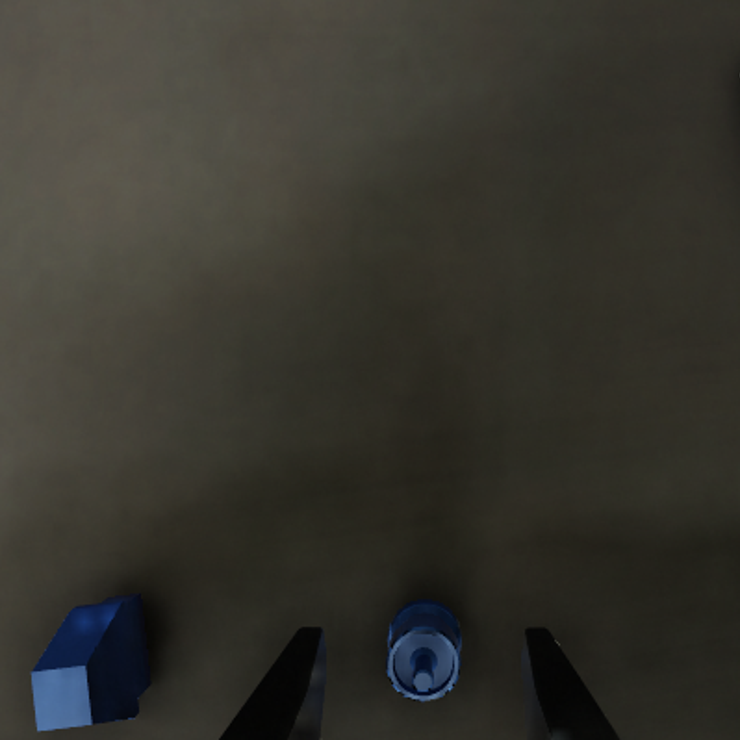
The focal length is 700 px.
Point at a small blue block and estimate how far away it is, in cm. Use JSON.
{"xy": [65, 681], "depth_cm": 11.6}
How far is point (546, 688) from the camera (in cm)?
10.7
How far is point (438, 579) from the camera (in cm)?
14.3
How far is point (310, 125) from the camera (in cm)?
14.5
